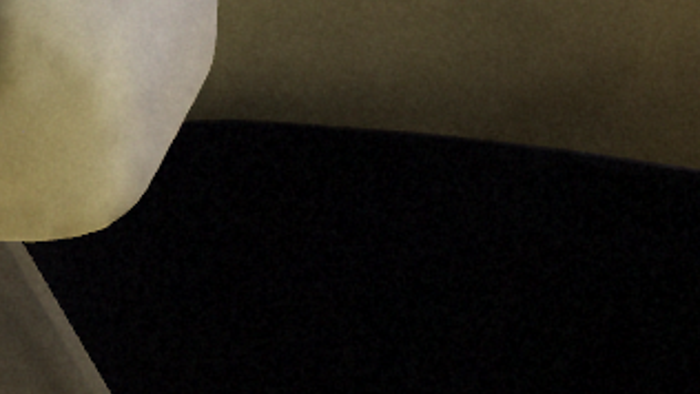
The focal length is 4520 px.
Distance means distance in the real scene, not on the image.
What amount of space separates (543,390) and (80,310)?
0.18m

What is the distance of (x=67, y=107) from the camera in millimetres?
1080

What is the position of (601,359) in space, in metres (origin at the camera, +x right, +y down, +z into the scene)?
(0.093, 0.060, 1.674)

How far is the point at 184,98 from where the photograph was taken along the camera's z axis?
1.12 metres

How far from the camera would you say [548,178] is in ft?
5.36

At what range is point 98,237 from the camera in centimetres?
162.4

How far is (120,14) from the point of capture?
3.544 ft

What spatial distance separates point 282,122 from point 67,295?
10.0cm

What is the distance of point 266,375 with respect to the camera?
1.69 meters

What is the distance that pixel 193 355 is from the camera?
66.06 inches

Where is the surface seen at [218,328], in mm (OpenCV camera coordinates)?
(-49, 49, 1673)

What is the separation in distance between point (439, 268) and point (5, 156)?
580 millimetres

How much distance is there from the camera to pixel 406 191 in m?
1.64

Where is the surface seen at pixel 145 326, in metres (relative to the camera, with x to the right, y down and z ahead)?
(-0.075, 0.048, 1.661)

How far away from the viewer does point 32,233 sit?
1109 mm
